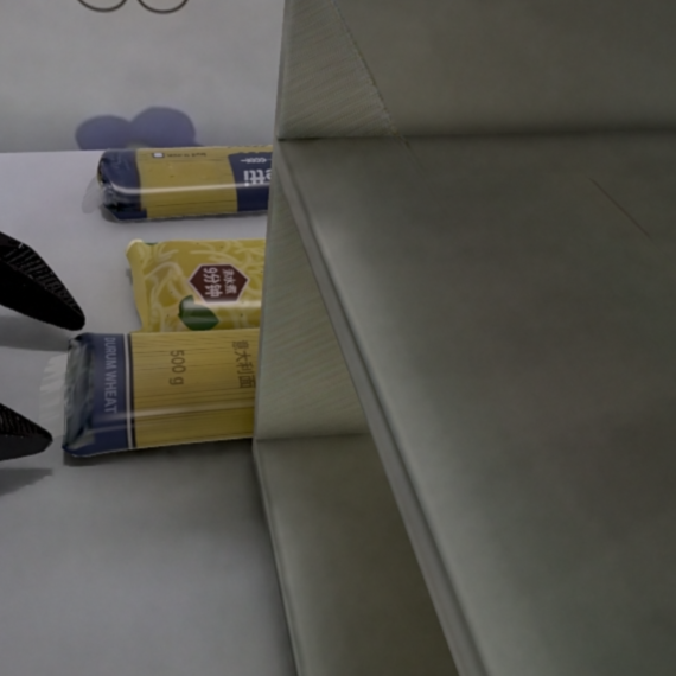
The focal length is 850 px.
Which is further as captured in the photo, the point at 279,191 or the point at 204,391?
the point at 204,391

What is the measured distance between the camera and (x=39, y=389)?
464 millimetres

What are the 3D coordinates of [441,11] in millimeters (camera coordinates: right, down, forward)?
(38, -119, 312)

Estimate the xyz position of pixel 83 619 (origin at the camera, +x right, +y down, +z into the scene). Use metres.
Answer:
(-0.105, 0.116, 0.350)

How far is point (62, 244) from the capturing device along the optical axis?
1.925 feet

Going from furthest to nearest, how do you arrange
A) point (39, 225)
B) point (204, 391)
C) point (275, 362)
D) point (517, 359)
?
point (39, 225)
point (204, 391)
point (275, 362)
point (517, 359)

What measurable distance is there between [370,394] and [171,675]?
18.4 cm

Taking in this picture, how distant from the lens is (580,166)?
32.7cm

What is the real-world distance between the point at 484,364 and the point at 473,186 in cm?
10.5

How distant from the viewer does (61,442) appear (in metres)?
0.43

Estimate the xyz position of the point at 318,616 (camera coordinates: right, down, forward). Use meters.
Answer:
(-0.008, 0.111, 0.342)

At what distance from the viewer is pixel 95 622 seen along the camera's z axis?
1.148ft

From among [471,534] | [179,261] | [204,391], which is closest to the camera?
[471,534]

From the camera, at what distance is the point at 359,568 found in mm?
363

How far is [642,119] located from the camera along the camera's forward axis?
0.36 meters

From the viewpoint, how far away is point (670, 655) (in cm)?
15.5

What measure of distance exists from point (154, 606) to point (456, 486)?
217 millimetres

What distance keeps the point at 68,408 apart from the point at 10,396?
4.7cm

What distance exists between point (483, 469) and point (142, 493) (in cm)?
25.7

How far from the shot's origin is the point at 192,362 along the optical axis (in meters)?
0.45

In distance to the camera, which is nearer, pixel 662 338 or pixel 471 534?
pixel 471 534

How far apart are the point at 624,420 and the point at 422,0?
17.8 centimetres

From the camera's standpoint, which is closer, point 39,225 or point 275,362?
point 275,362
